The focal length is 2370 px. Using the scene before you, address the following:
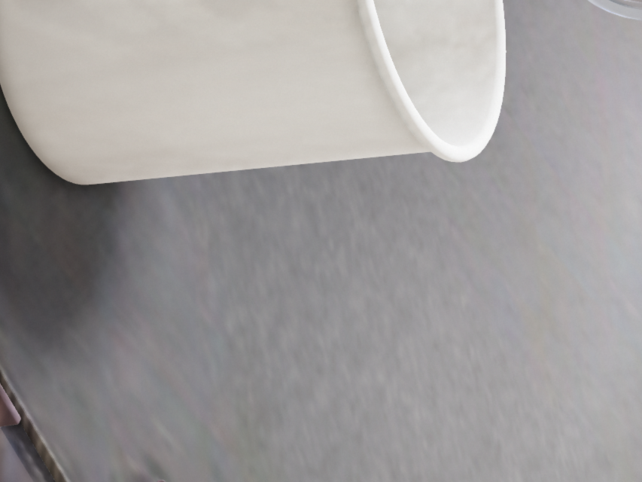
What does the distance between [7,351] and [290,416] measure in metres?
0.14

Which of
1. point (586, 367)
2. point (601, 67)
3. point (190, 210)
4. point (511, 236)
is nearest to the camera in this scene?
point (190, 210)

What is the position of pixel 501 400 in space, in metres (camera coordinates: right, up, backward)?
(0.058, -0.051, -0.764)

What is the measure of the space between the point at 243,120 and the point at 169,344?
0.287 feet

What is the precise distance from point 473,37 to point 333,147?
0.184 feet

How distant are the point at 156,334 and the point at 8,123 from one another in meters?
0.07

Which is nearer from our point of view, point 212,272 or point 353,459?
point 212,272

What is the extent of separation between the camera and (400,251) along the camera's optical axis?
0.70m

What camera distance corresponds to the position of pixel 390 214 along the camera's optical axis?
702 mm

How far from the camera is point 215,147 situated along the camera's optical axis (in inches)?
19.94

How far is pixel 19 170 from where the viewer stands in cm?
51.4

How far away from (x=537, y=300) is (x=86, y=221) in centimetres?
30.3

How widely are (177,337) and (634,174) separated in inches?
16.03

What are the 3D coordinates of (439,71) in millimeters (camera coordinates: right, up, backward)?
(27, 39, -538)

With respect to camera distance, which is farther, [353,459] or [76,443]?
[353,459]

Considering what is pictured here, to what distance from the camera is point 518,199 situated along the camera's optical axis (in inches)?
31.82

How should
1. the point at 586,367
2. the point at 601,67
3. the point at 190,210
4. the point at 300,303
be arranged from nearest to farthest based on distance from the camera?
1. the point at 190,210
2. the point at 300,303
3. the point at 586,367
4. the point at 601,67

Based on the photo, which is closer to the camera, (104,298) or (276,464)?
(104,298)

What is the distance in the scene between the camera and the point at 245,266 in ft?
2.00

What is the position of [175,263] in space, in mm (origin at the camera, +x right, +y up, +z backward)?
(-35, -5, -574)

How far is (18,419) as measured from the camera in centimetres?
50.2

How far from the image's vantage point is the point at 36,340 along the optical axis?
1.674 feet

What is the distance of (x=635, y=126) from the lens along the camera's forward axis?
0.95m
